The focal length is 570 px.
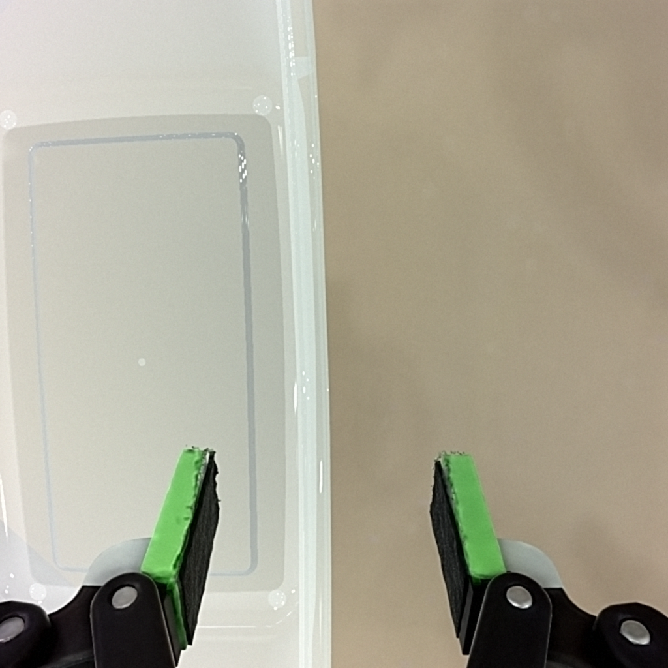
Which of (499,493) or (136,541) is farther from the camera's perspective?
(499,493)

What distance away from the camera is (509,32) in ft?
0.90

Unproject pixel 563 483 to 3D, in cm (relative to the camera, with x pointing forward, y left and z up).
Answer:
(28.7, -11.5, -7.5)

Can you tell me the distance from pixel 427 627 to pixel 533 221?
21.4 centimetres

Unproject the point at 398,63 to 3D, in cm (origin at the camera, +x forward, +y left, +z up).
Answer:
(27.9, -3.2, 13.2)

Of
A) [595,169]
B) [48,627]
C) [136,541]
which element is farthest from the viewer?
[595,169]

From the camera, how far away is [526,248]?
280 millimetres

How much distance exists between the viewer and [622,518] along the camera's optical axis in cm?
28.5

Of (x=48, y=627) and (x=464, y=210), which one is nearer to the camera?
(x=48, y=627)

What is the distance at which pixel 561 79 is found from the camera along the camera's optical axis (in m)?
0.27

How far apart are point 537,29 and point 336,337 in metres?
0.18

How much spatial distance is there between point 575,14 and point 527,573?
0.26 metres

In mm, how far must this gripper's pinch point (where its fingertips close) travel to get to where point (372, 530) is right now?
158

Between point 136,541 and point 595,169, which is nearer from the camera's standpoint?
point 136,541

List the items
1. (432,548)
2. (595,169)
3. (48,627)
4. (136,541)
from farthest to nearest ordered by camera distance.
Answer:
(432,548), (595,169), (136,541), (48,627)

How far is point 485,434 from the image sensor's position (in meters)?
0.29

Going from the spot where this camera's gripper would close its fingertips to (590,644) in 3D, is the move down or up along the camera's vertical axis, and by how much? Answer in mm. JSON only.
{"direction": "down", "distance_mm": 18}

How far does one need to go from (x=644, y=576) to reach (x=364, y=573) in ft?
0.46

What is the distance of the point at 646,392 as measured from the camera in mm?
280

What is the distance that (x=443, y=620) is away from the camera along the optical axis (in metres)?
0.30

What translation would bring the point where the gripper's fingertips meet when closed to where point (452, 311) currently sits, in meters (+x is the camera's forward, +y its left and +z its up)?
(0.130, -0.061, 0.049)

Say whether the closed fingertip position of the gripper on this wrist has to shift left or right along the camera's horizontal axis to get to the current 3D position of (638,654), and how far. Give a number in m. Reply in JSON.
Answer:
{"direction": "right", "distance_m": 0.053}

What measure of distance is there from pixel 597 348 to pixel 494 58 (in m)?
0.15

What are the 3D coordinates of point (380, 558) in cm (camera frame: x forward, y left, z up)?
(29.8, -2.4, -11.7)

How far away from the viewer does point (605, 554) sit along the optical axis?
0.29m

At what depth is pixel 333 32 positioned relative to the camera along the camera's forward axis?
0.28 meters

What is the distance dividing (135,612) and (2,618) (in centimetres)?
2.3
